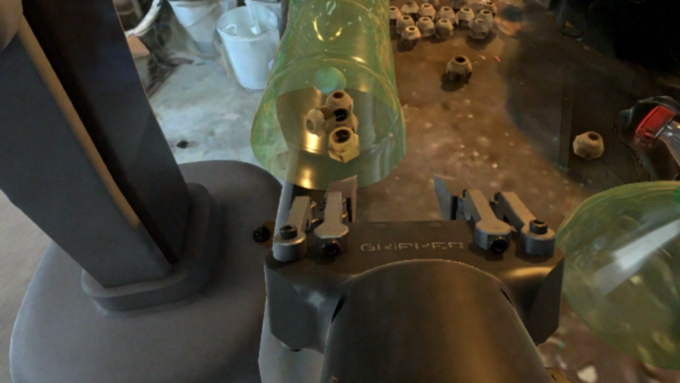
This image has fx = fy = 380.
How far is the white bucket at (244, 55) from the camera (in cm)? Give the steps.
Physical span ~ 21.3 cm
Opposite edges: (228, 56), (279, 36)
Apparent span = sqrt((279 - 228)**2 + (56 - 36)**2) = 55 px
Depth = focal length * physical span / apparent span = 380 * 21.3 / 55 = 147.2 cm
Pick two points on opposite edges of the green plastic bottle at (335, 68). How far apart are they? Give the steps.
Physical span ~ 9.6 cm
Opposite edges: (268, 78), (393, 61)
Apparent span = sqrt((393 - 268)**2 + (78 - 61)**2) = 126 px
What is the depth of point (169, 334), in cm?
69.7
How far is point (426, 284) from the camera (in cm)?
8.0
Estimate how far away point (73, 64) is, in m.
0.396
